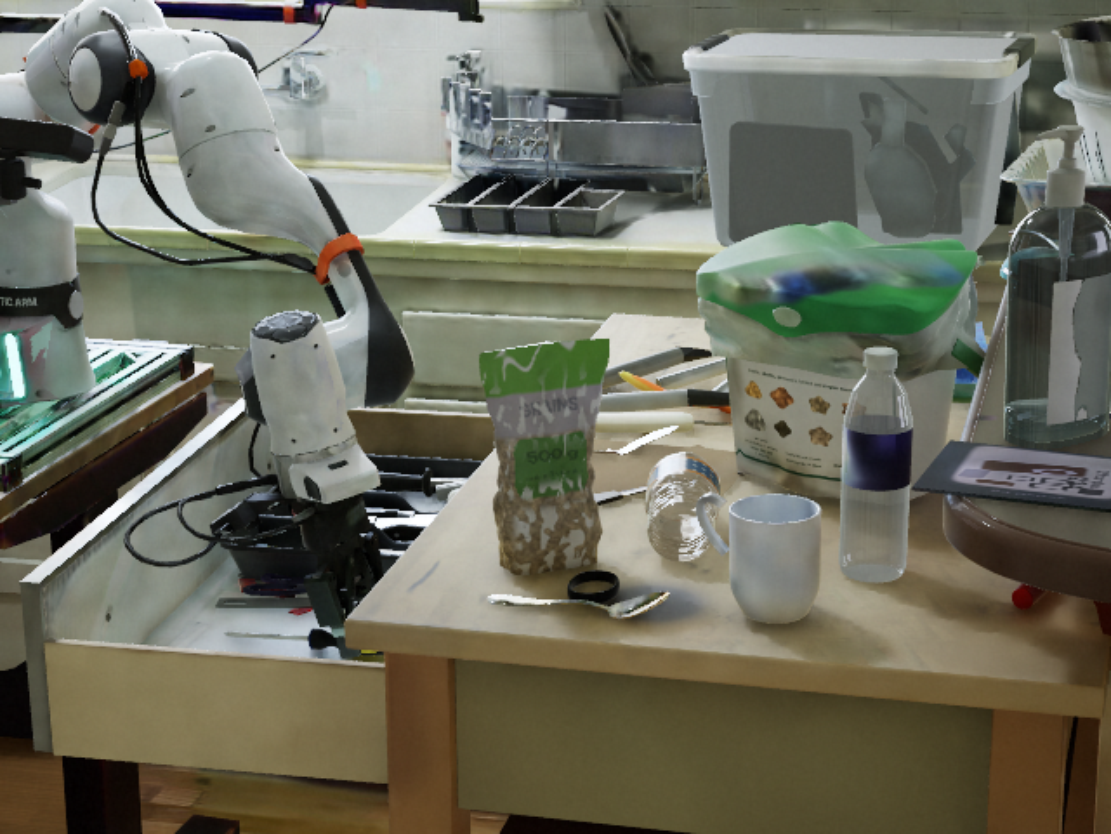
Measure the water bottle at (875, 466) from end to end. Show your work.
True size: about 21.6 cm
Edges: (872, 582), (880, 347)
Size in pixels = sqrt((880 - 872)^2 + (582 - 347)^2) = 235 px
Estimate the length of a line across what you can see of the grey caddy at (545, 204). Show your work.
True size: about 26.3 cm
Edges: (434, 201), (615, 206)
Size in pixels = sqrt((615 - 434)^2 + (206 - 201)^2) = 181 px
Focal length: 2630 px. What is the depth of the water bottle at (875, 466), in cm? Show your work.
Depth = focal length * true size / size in pixels = 2630 * 21.6 / 235 = 241.7 cm
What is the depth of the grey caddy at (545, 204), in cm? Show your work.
Depth = focal length * true size / size in pixels = 2630 * 26.3 / 181 = 382.1 cm
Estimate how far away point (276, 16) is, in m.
3.422
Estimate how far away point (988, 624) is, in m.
2.309
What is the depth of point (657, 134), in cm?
389.1
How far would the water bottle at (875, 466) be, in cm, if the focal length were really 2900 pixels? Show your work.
Depth = focal length * true size / size in pixels = 2900 * 21.6 / 235 = 266.6 cm
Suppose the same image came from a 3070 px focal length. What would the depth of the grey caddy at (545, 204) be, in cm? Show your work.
Depth = focal length * true size / size in pixels = 3070 * 26.3 / 181 = 446.1 cm
